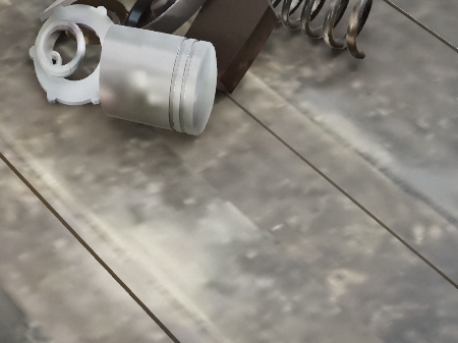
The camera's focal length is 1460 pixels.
Give me the width of the piston, please. Use cm. Leave out the unit.

9

how far is the piston at pixel <128, 83> from the toothed washer at pixel <49, 34> in real life
Use cm. Leave out the unit.

12

